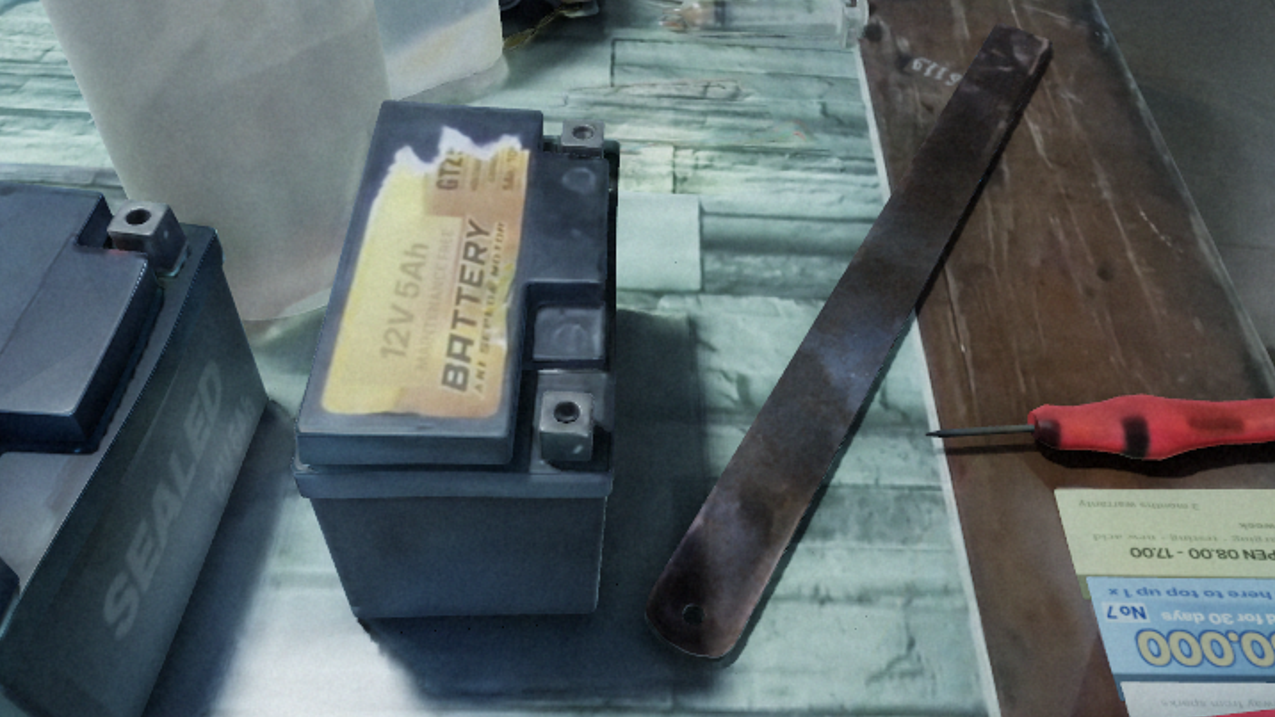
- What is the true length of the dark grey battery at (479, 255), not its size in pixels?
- It's 5.4 inches long.
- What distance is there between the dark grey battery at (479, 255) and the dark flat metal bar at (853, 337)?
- About 6.0 inches apart.
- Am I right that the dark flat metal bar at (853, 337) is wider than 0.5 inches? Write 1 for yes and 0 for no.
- 1
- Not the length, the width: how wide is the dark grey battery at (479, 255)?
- Roughly 2.7 inches.
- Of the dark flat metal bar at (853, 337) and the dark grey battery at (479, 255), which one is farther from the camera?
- The dark flat metal bar is farther.
